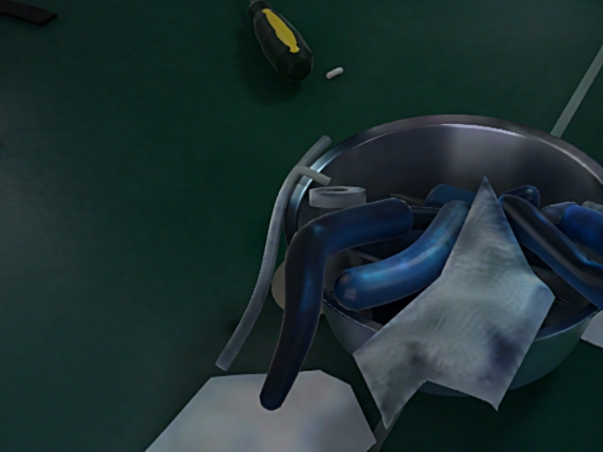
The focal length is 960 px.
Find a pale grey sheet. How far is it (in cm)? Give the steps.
Position in the image: (470, 299)
Endpoints: (422, 292), (519, 364)
Size in the image = sqrt((519 - 422)^2 + (364 - 292)^2) = 121 px
Actual size: about 4.5 cm
Distance from the camera = focal length * actual size / size in the image = 960 * 4.5 / 121 = 35.7 cm
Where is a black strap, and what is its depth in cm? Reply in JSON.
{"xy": [22, 12], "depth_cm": 67.4}
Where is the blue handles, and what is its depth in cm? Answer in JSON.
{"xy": [360, 291], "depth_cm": 34.8}
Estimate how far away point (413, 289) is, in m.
0.36
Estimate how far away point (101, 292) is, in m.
0.46
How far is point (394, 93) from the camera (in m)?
0.57
